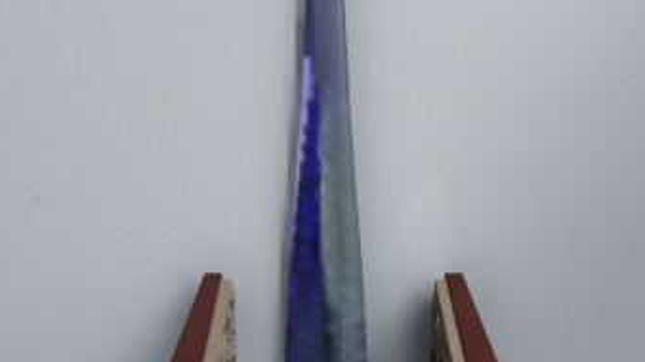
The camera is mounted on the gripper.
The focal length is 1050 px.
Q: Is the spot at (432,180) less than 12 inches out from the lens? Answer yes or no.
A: yes
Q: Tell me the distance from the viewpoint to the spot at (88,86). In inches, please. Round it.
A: 8 inches
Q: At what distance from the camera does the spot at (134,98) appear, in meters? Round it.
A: 0.20 meters
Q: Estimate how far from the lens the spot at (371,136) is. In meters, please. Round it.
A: 0.20 meters
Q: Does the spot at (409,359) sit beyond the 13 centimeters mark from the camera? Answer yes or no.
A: yes
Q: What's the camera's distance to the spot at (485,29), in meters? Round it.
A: 0.19 meters
